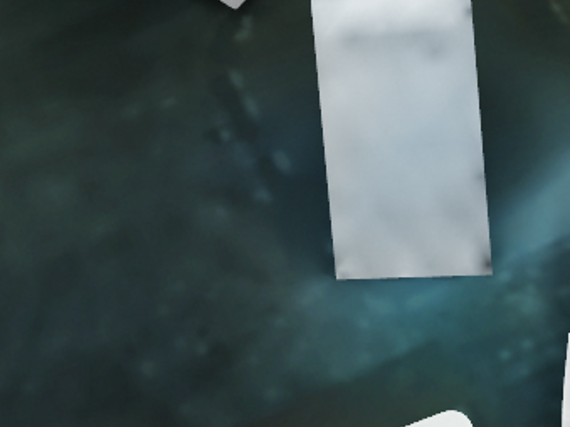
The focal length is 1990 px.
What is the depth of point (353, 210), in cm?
96.2
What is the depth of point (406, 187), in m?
0.954
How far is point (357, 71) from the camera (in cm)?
93.1
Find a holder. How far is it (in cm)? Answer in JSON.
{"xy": [439, 207], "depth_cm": 95.6}
